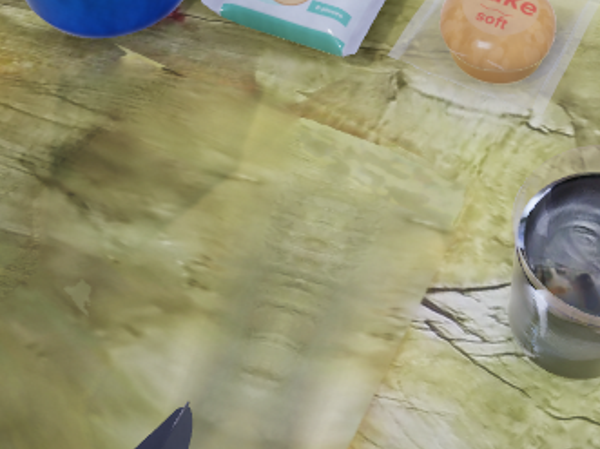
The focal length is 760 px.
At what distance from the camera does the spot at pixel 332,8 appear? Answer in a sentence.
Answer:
In this image, the depth of the spot at pixel 332,8 is roughly 0.438 m.
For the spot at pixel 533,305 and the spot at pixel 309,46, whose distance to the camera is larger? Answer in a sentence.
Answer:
When the spot at pixel 533,305 and the spot at pixel 309,46 are compared by camera distance, the farther is the spot at pixel 309,46.
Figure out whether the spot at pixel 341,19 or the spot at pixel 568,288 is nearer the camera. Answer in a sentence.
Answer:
Between the spot at pixel 568,288 and the spot at pixel 341,19, the lens is nearest to the spot at pixel 568,288.
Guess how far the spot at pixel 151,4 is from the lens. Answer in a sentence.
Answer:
Measured from the camera, the spot at pixel 151,4 is 0.464 m away.
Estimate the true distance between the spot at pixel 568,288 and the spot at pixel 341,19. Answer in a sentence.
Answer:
In the real scene, the spot at pixel 568,288 and the spot at pixel 341,19 are separated by 0.213 m, point to point.
